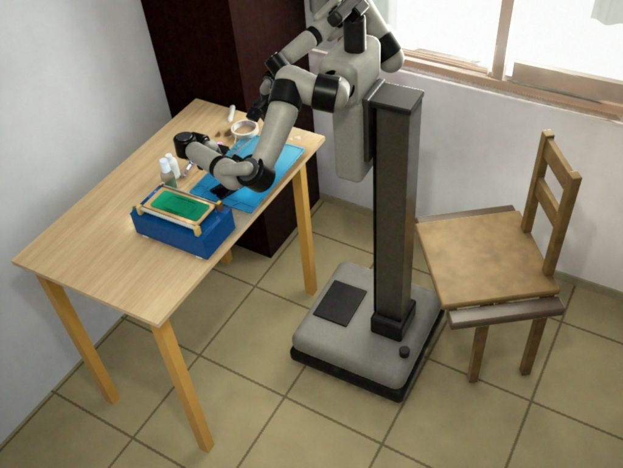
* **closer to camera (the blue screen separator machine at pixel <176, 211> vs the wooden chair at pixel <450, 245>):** blue screen separator machine
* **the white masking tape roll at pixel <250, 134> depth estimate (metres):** 2.32
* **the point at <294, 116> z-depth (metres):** 1.68
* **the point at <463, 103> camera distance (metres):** 2.53
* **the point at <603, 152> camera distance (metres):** 2.36
